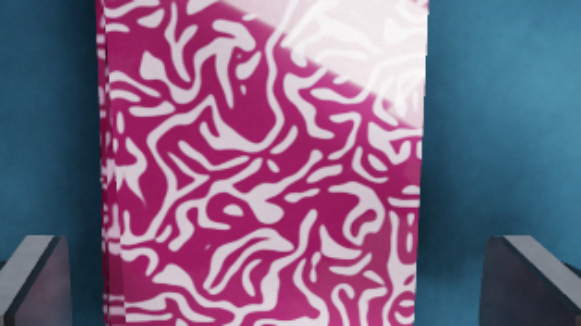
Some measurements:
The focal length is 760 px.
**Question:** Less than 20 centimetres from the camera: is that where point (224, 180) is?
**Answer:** yes

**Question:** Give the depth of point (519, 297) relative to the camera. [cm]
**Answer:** Around 13.2 centimetres.

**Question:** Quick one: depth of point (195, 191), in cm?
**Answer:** Its depth is about 14.2 centimetres.

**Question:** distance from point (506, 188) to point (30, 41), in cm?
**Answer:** Approximately 10.3 centimetres.

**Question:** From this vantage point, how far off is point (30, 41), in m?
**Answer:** That's 0.149 metres.

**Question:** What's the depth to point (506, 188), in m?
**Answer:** 0.165 metres or so.

